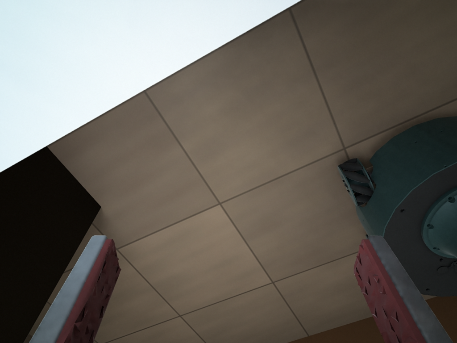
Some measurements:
(1) What's the end-effector-frame vertical offset between the gripper's line and the spot at pixel (130,7)?
Solution: Up: 0.077 m.
(2) What lateral and vertical jog brings the TCP onto the line toward the spot at pixel (37,60)?
Solution: Left: 0.098 m; up: 0.053 m.
(3) Give the along-axis distance from the fingertip plane to the spot at pixel (37,60).
Solution: Around 0.079 m.
(4) Is the spot at pixel (130,7) leftward or rightward of the gripper?
Solution: Left.
(5) How much does the wrist need to advance for the fingertips to be even with the spot at pixel (130,7)?
Solution: Around 0.079 m.
(6) What's the sideways correction so the jaws line up with the spot at pixel (31,149)?
Solution: Left: 0.116 m.
(7) How far away along the pointing direction is the spot at pixel (31,149) from the gripper fingertips?
Solution: Around 0.079 m.
